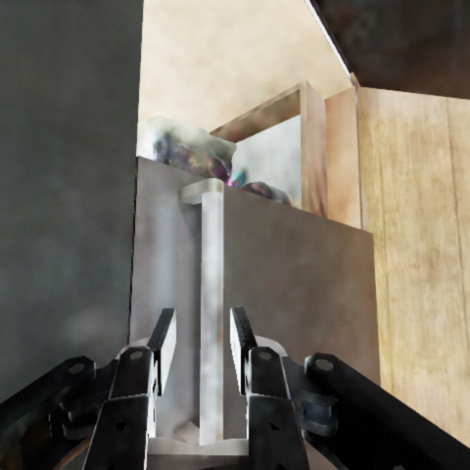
the surface at [291, 243] relative offset (hand frame) = Right 10.3 cm, up 1.8 cm, forward 14.9 cm.
the surface at [231, 188] relative offset (hand frame) = Right 2.4 cm, up 7.9 cm, forward 8.7 cm.
the surface at [258, 240] relative offset (hand frame) = Right 5.3 cm, up 3.0 cm, forward 10.3 cm.
